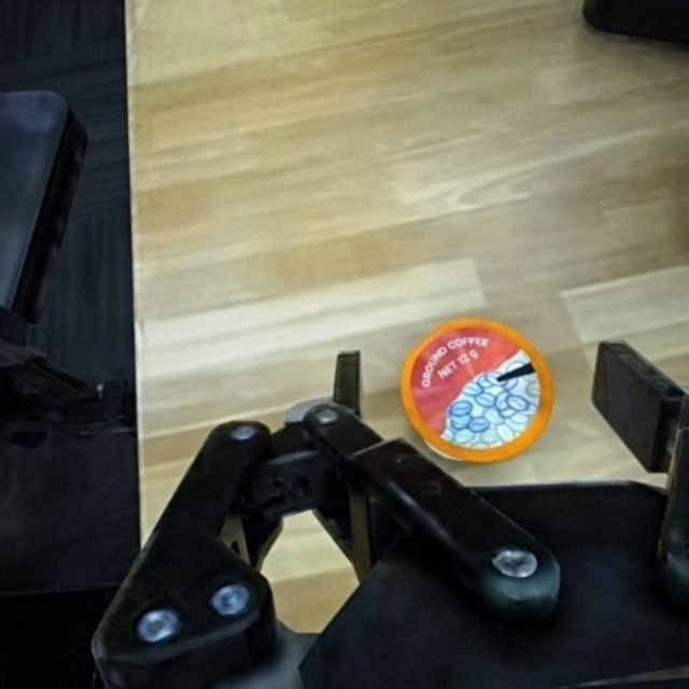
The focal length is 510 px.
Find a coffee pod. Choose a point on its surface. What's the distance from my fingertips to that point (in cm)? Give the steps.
Where the fingertips would meet: at (470, 364), depth ≈ 17.0 cm
Coffee pod: at (477, 387), depth ≈ 17.4 cm
Forward = object depth - fingertip depth = 17.4 - 17.0 = 0.4 cm
Right of the fingertips ≈ 0.3 cm
Down from the fingertips ≈ 0.8 cm
Straight-line distance = sqrt(forward^2 + right^2 + down^2) = sqrt(0.4^2 + 0.3^2 + 0.8^2) = 0.9 cm
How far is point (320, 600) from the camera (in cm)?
19.2
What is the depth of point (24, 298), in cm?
24.9
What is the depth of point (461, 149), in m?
0.27
